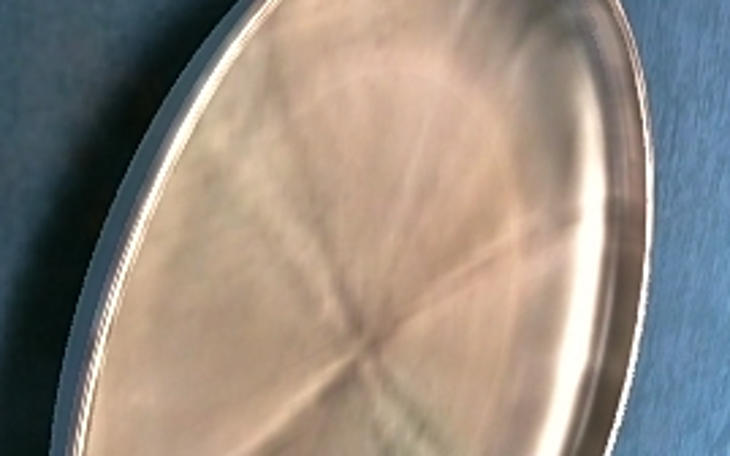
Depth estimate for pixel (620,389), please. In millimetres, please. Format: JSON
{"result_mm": 241}
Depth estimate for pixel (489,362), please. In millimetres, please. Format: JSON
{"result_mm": 227}
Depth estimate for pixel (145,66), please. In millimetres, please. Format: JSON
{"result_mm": 149}
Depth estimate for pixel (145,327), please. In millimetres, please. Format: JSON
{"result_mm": 154}
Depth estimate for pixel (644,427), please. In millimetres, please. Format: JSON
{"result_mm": 294}
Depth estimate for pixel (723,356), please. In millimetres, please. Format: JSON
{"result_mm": 326}
